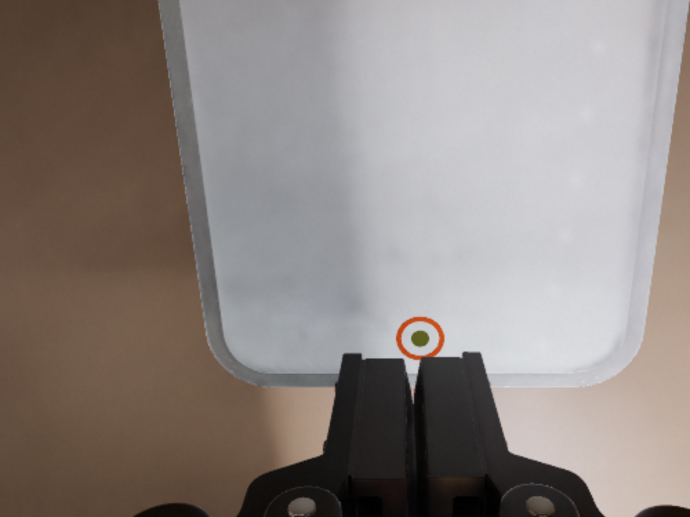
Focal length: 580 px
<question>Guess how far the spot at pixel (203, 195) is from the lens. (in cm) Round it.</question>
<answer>19 cm or so.</answer>
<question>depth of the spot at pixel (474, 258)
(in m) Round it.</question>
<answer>Around 0.18 m.</answer>
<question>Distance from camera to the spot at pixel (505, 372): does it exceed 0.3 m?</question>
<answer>no</answer>
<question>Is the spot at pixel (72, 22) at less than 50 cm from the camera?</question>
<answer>yes</answer>
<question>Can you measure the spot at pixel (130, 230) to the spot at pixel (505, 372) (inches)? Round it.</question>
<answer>~9 in</answer>
